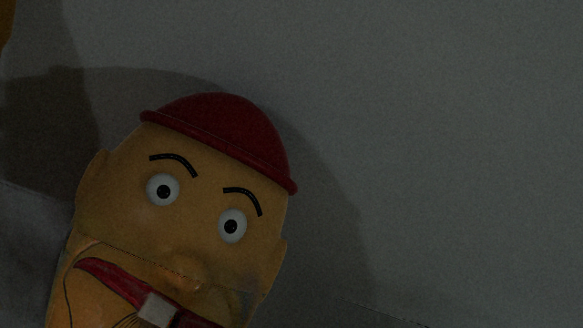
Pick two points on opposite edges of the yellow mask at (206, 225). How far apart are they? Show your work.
True size ≈ 17.4 cm
Edge pixels: (75, 196), (286, 243)
Apparent size = sqrt((286 - 75)^2 + (243 - 196)^2) = 216 px
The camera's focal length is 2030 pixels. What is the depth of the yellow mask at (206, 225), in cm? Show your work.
Distance from the camera = focal length * true size / apparent size = 2030 * 17.4 / 216 = 163.5 cm
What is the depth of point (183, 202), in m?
1.57
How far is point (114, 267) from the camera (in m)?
1.58
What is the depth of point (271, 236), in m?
1.62
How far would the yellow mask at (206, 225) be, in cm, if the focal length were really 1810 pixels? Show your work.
Distance from the camera = focal length * true size / apparent size = 1810 * 17.4 / 216 = 145.8 cm
